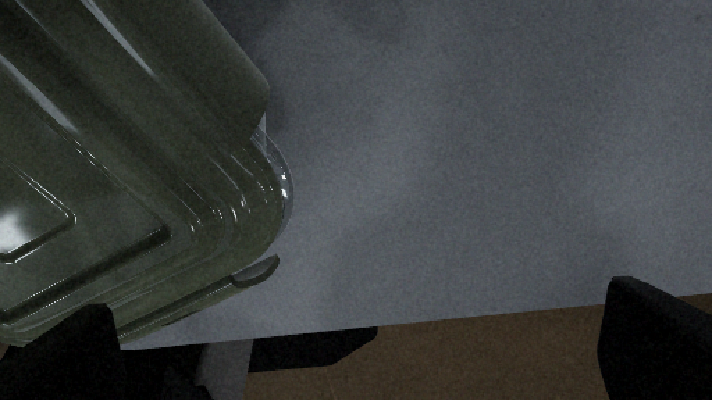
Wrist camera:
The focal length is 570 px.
The spot at column 497, row 189 sits deeper in the scene than the spot at column 249, row 96, by 0.071 meters.
Seen from the camera, the spot at column 27, row 307 lies at a depth of 0.136 meters.
In this photo, of the spot at column 110, row 278 and the spot at column 113, row 135, the one closer to the camera is the spot at column 113, row 135.
The actual distance between the spot at column 497, row 189 and the spot at column 110, row 278 is close to 0.119 meters.
From the look of it, the spot at column 456, row 125 is 0.172 meters from the camera.
In camera coordinates, the spot at column 342, row 139 has a depth of 0.175 meters.
The distance from the spot at column 456, row 125 to the spot at column 113, row 135 is 0.101 meters.
